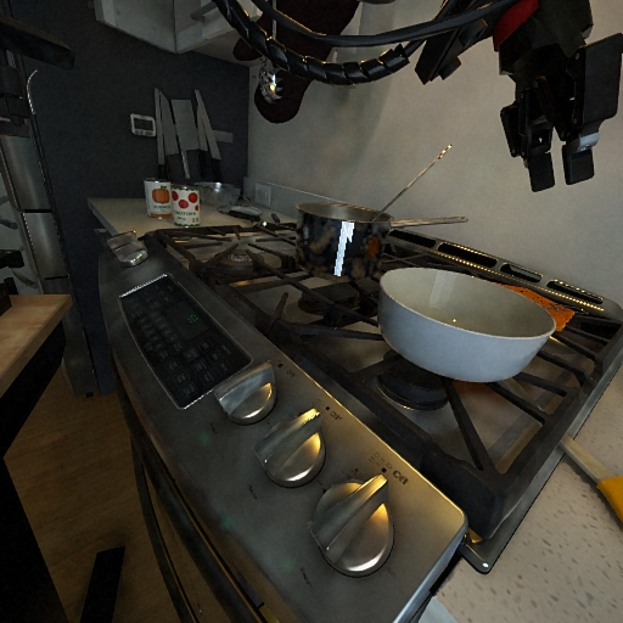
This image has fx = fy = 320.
what is distance of the steel pot @ [348, 253] to the camera
(in m) Roughly is fine.
=> 0.50
What's the depth to the kitchen timer @ [138, 125] in m? Roughly is fine.
=> 1.14
Tell me the distance from the viewpoint to the range knob @ [355, 549]. (in m) Roughly is fine.
=> 0.19
Checking: how far is the white bowl @ [433, 310] from my camera right now in m? Roughly is fine.
=> 0.44
How much farther than pixel [23, 361] is pixel [59, 282] from the camera in m? Roughly is fine.
=> 0.83
How far into the scene is pixel [537, 329], counting from the camera in m? Roughly is fine.
=> 0.34
Compute the depth of pixel [207, 357] in camera coordinates. (in m) Roughly is fine.
=> 0.37
Which is the far one, pixel [162, 343] or pixel [556, 427]?
=> pixel [162, 343]
